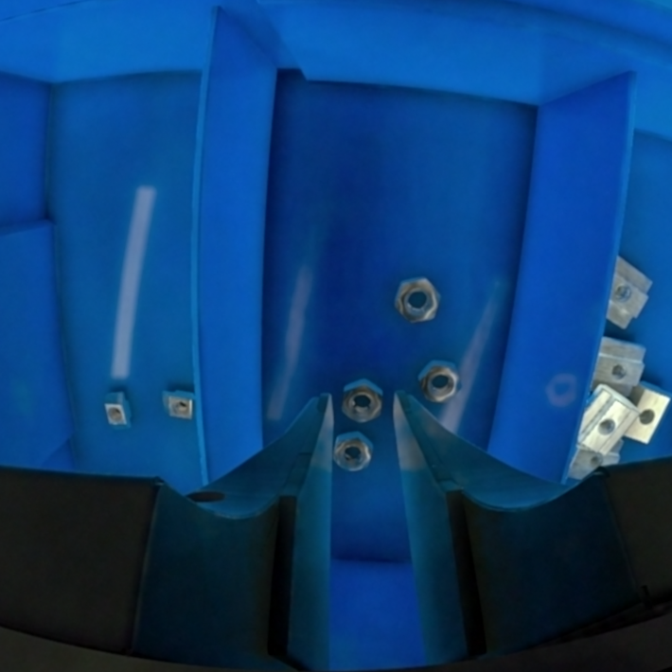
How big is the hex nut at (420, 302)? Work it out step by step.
Real size ≈ 1.4 cm
Opposite edges: (400, 283), (434, 316)
Size in pixels = √((434 - 400)² + (316 - 283)²) = 47 px
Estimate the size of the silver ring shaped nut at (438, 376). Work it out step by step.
Real size ≈ 1.4 cm
Opposite edges: (433, 360), (446, 402)
Size in pixels = √((446 - 433)² + (402 - 360)²) = 44 px
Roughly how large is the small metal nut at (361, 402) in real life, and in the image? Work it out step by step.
Real size ≈ 1.5 cm
Opposite edges: (359, 422), (364, 378)
Size in pixels = √((364 - 359)² + (422 - 378)²) = 44 px
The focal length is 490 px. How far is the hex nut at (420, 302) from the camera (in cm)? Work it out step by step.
Distance = focal length · real size / size in pixels = 490 · 1.4 / 47 = 14.6 cm
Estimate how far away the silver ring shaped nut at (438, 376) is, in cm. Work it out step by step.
Distance = focal length · real size / size in pixels = 490 · 1.4 / 44 = 15.6 cm
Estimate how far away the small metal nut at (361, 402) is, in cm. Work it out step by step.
Distance = focal length · real size / size in pixels = 490 · 1.5 / 44 = 16.7 cm
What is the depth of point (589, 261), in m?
0.101
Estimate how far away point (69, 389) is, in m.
0.155
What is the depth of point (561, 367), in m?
0.112
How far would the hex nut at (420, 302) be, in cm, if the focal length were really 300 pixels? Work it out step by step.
Distance = focal length · real size / size in pixels = 300 · 1.4 / 47 = 8.9 cm
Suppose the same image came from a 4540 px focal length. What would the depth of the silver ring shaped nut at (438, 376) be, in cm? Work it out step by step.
Distance = focal length · real size / size in pixels = 4540 · 1.4 / 44 = 144.5 cm
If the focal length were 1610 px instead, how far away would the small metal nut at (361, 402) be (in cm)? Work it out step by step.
Distance = focal length · real size / size in pixels = 1610 · 1.5 / 44 = 54.9 cm
